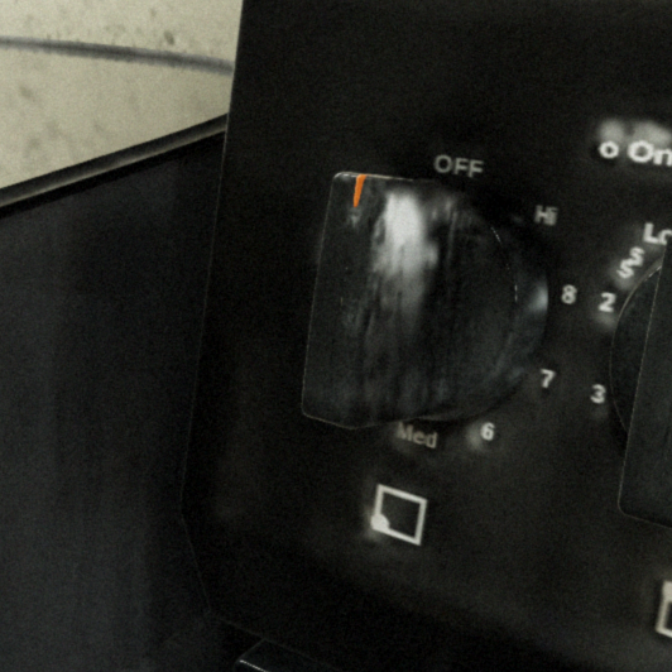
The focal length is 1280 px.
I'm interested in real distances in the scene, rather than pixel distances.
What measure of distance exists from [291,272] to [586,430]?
0.09m

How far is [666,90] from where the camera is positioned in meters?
0.26

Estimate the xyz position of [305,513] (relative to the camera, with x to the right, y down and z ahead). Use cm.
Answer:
(-0.8, 4.4, 31.7)

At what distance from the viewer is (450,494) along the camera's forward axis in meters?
0.29

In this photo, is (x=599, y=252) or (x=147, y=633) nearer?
(x=599, y=252)

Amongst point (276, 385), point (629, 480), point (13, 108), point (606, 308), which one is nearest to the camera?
point (629, 480)

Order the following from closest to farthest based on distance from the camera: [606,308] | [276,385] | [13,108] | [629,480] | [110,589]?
[629,480]
[606,308]
[276,385]
[110,589]
[13,108]

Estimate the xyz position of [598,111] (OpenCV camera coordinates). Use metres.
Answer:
(0.054, -0.047, 0.267)

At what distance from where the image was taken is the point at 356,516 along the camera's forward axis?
0.31m

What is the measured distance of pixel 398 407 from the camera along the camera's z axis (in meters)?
0.27

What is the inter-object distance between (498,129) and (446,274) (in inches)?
1.36

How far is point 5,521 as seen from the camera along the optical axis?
31.1cm

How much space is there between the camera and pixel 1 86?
1.378 feet

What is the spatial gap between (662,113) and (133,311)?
0.15 m

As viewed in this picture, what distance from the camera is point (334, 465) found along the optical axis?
311 millimetres

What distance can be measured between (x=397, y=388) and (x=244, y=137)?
0.09 metres

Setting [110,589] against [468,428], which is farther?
[110,589]

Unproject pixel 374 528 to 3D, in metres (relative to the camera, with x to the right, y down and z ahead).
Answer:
(0.009, 0.046, 0.305)

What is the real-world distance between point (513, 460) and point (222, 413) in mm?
85

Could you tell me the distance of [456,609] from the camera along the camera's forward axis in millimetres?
293

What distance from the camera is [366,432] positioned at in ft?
1.00

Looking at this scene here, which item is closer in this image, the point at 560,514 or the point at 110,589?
the point at 560,514

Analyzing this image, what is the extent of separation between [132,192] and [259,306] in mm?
44
